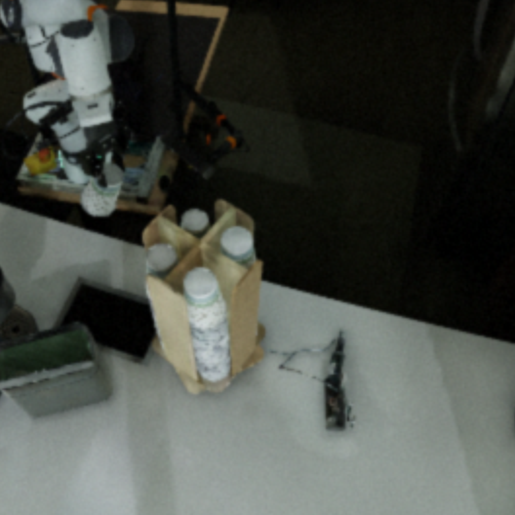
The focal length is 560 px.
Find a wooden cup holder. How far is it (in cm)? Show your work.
Location: (176, 328)
Edges: (152, 301), (259, 292)
Size in pixels = √((259 - 152)² + (301 - 292)²) = 107 px
True size ≈ 21.5 cm
Distance = focal length × true size / size in pixels = 560 × 21.5 / 107 = 112.5 cm
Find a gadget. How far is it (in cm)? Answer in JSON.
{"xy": [332, 404], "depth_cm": 129.3}
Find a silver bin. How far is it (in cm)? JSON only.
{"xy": [67, 391], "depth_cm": 119.4}
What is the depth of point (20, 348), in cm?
119.1
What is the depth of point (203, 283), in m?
1.020
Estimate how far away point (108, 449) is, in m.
1.239
